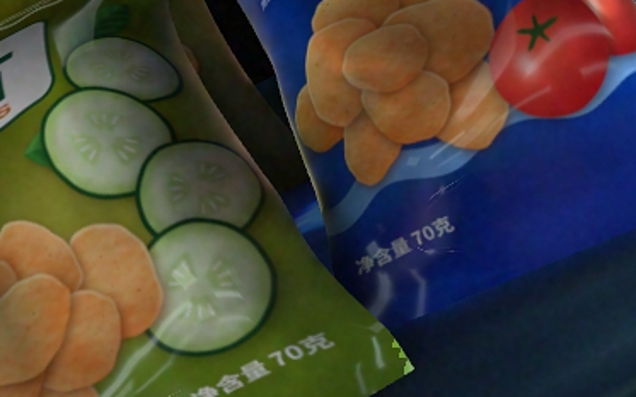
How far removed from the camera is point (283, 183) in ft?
0.93

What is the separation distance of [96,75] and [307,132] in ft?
0.24

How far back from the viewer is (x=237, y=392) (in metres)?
0.15

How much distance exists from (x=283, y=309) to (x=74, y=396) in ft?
0.20

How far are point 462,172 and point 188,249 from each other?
8.6 cm

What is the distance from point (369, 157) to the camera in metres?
0.18

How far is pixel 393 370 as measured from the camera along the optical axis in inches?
6.33

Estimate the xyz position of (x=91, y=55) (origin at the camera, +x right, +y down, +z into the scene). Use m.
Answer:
(-0.075, -0.048, 0.194)

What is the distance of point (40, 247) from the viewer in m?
0.17

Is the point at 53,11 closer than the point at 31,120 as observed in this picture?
No

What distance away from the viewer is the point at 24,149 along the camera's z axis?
180 mm

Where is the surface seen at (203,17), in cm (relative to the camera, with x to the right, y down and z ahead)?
(-5.9, -9.5, 29.7)

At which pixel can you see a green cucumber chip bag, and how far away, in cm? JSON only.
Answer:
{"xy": [41, 137], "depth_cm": 17.9}

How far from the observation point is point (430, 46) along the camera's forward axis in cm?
16.5

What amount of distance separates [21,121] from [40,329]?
0.07 meters

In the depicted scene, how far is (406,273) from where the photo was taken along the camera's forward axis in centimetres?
17.5

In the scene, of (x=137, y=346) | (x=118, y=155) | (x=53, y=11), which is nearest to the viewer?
(x=137, y=346)

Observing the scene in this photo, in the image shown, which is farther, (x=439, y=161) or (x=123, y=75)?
(x=123, y=75)
